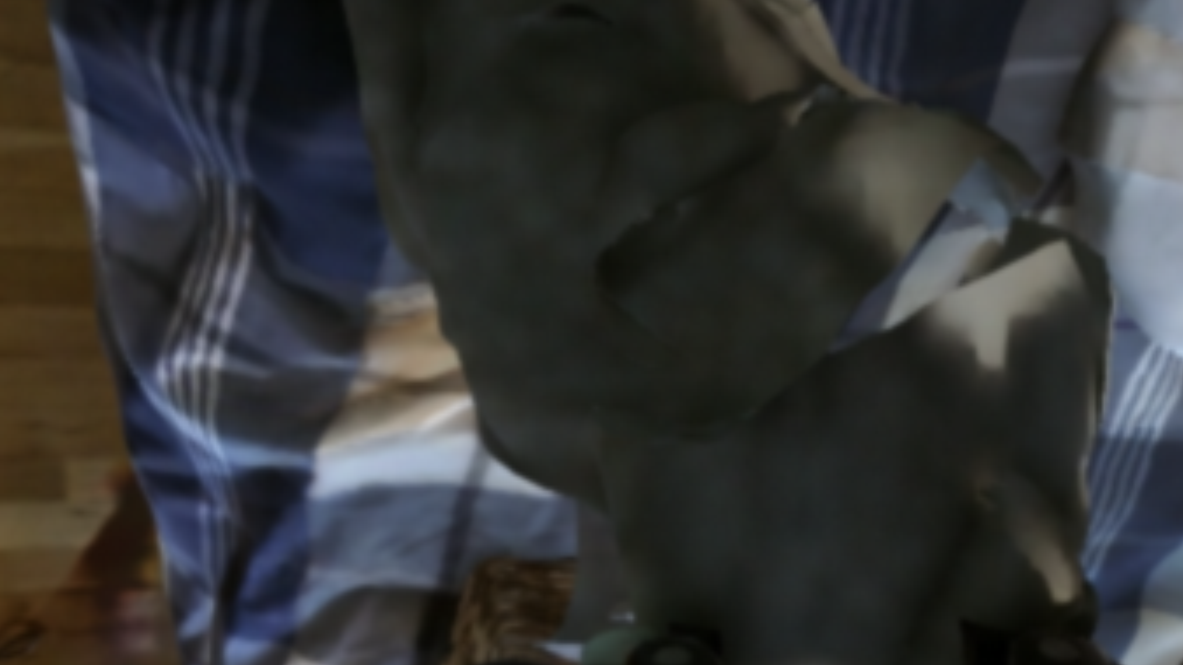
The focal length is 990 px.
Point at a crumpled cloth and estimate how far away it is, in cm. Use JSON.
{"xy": [708, 152], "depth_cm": 15.7}
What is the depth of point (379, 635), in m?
0.54
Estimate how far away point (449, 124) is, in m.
0.18
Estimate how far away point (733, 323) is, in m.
0.14
